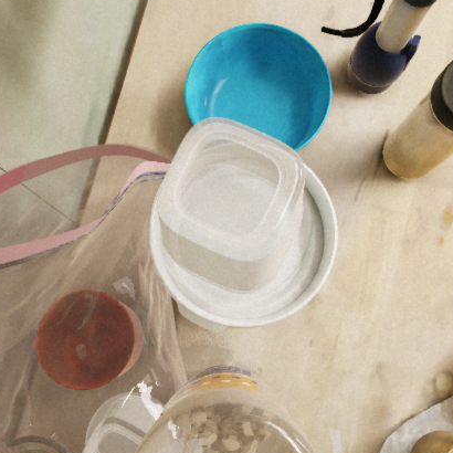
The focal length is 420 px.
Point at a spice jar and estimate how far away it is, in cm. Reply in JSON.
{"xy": [408, 140], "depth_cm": 32.0}
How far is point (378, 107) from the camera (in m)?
0.374
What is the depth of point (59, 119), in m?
0.317
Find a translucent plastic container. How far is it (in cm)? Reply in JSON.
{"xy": [257, 212], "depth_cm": 15.1}
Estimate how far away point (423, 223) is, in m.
0.362
